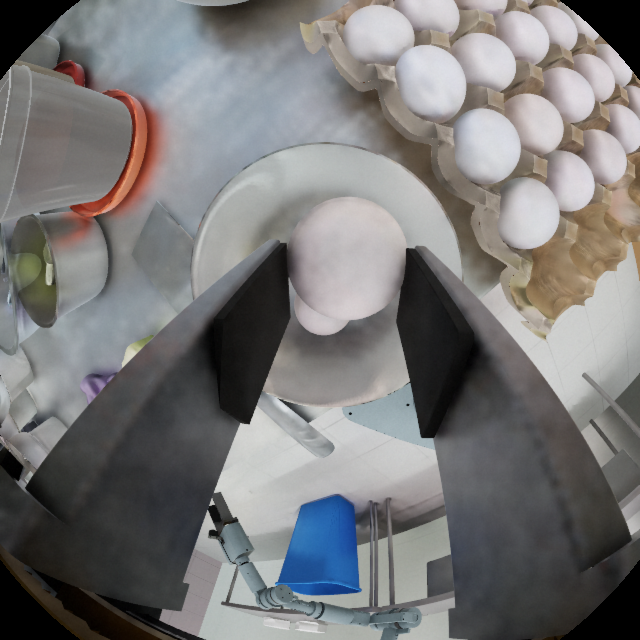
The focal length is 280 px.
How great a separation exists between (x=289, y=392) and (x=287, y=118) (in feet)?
0.74

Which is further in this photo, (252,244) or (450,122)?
(252,244)

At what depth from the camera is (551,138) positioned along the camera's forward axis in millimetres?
94

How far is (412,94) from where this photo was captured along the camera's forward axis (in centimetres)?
10.7

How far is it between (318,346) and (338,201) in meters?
0.17

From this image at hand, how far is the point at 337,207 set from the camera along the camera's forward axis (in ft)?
0.26

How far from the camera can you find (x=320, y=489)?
1.64 meters

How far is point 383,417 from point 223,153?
90.9 cm

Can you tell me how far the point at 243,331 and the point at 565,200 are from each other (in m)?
0.20

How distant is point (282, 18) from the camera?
0.14 metres

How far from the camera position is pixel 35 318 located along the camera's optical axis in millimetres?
199

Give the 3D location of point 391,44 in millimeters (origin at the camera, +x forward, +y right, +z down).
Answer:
(92, 39, -149)

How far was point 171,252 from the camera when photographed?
0.777ft

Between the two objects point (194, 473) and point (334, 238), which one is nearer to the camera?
point (194, 473)

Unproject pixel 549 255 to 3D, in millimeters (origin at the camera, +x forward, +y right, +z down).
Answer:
(154, 175, -49)

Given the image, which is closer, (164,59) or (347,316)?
(347,316)

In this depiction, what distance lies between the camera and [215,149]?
0.20m
